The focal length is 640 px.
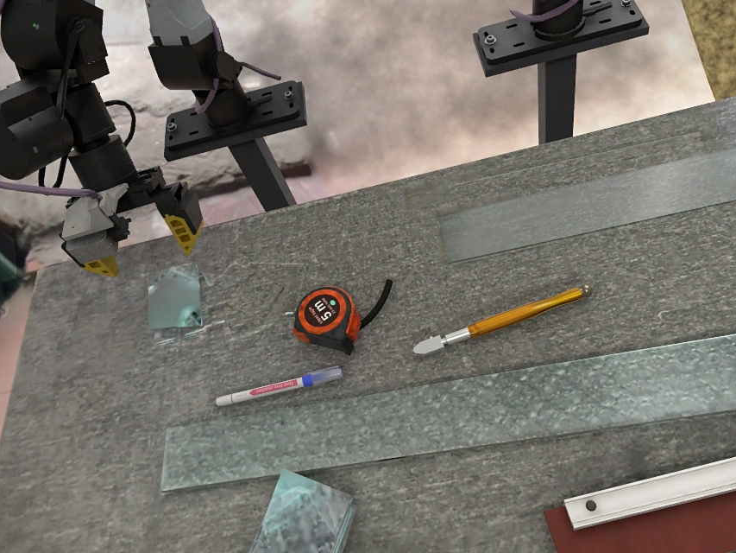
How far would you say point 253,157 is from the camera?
95.0 centimetres

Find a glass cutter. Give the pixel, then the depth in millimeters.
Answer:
[430, 348], 639 millimeters

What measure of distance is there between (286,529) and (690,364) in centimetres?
38.5

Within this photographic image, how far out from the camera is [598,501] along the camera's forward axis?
1.712 feet

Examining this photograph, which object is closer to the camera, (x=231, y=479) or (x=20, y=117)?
(x=20, y=117)

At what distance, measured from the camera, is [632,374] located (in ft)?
1.913

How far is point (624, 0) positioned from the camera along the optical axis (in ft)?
2.713

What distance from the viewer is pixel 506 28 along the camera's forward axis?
2.842ft

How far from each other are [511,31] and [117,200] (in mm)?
555

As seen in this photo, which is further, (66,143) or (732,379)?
(66,143)

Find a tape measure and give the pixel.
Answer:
[330, 322]

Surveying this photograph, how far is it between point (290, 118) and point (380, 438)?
1.560 feet

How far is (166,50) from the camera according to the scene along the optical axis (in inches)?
30.33

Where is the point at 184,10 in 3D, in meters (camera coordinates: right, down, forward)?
(-0.214, -0.309, 0.741)

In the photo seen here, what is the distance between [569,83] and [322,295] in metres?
0.496

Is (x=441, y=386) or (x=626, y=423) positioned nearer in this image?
(x=626, y=423)

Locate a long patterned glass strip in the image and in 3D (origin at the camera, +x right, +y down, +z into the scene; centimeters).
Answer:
[537, 410], at (15.4, 12.2, 58.5)

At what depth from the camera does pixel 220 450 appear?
63.6 centimetres

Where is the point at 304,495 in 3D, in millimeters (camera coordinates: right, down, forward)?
(-56, 192, 559)

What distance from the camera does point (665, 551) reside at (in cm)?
49.8
